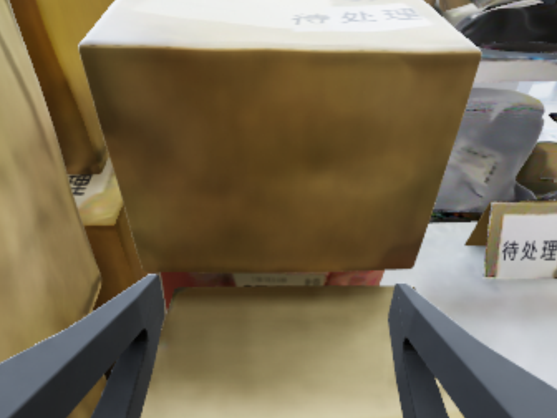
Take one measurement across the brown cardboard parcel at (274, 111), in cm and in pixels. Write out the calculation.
True size ≈ 13.7 cm
Endpoints: (96, 111), (464, 111)
Size in the image = 464 - 96 = 368 px
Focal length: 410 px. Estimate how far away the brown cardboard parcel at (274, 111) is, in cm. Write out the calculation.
Distance = focal length · true size / size in the image = 410 · 13.7 / 368 = 15.3 cm
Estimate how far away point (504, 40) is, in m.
0.48
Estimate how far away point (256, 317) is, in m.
0.22
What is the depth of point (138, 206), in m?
0.17
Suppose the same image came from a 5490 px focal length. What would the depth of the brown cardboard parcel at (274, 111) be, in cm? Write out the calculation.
Distance = focal length · true size / size in the image = 5490 · 13.7 / 368 = 204.4 cm
